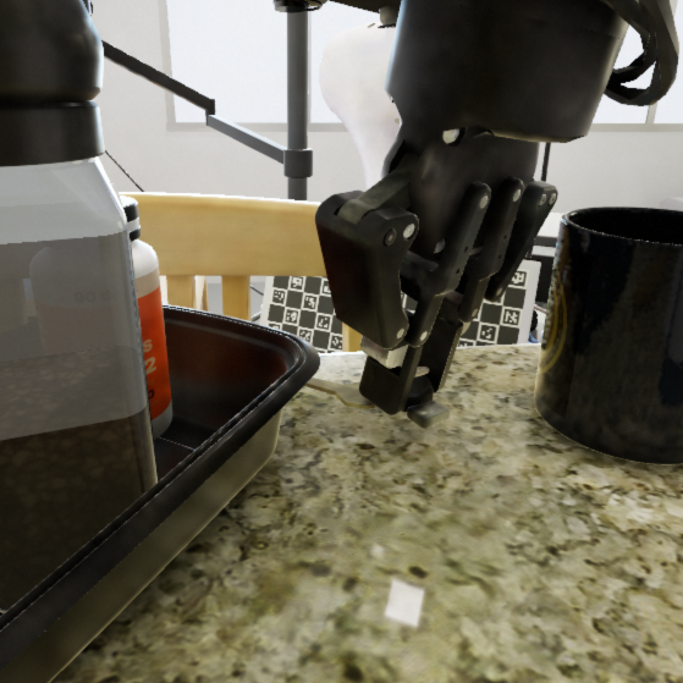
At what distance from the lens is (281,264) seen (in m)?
0.45

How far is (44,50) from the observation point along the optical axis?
12.6 centimetres

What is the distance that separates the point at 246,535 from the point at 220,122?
1.03 metres

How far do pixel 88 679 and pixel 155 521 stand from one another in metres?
0.05

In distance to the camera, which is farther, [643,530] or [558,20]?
[643,530]

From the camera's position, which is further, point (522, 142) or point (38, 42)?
point (522, 142)

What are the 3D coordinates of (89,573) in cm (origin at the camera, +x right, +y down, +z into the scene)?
(-5.9, 5.4, 13.9)

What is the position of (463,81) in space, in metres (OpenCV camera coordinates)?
(0.038, -0.080, 0.175)

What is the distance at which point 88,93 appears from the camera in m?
0.14

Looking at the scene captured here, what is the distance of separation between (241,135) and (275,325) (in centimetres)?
52.3

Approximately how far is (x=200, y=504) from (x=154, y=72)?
3.394 ft

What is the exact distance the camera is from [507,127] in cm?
17.9

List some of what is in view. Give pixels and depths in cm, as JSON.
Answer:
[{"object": "black mug", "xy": [618, 314], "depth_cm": 24.3}, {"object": "clear bottle", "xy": [44, 369], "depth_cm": 15.1}]

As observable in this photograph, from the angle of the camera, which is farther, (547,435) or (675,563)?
(547,435)

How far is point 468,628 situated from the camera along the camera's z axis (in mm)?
184

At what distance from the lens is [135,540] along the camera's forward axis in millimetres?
149

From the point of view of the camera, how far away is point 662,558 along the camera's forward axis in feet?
0.70

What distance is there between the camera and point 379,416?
293 millimetres
